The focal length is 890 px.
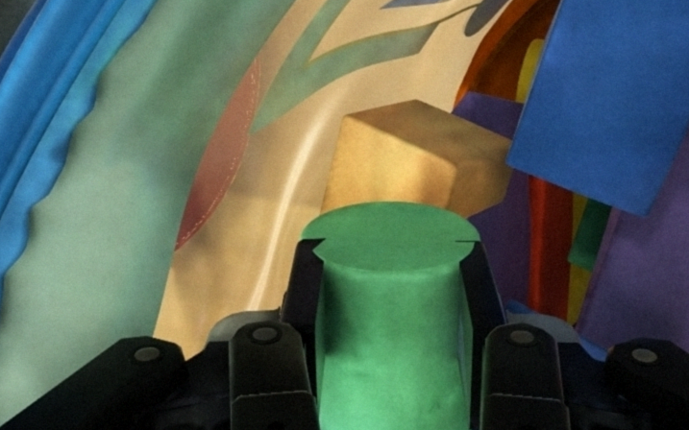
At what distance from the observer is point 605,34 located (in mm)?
194

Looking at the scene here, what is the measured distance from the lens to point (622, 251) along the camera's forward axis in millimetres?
242

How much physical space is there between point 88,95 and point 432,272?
0.259ft

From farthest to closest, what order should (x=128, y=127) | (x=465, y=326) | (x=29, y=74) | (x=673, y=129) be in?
(x=673, y=129), (x=465, y=326), (x=128, y=127), (x=29, y=74)

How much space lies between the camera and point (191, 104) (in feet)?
0.462

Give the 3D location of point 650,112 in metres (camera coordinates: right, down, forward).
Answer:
(0.069, -0.023, 0.198)

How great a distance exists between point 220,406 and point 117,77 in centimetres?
5.4

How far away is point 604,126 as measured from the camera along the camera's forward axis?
0.202 metres

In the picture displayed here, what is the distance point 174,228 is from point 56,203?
1.14 inches

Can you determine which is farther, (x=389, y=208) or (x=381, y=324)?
(x=389, y=208)

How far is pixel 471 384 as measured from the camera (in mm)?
158

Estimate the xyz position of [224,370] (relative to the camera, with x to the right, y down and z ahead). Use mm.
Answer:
(-20, 25, 147)

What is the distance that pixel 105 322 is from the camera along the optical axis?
0.164m

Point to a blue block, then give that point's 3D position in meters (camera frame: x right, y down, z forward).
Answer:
[639, 25], at (0.065, -0.042, 0.192)

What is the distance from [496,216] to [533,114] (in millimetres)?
82

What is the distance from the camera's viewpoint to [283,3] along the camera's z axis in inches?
5.42

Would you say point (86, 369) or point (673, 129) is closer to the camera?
point (86, 369)

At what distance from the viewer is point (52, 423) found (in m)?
0.126
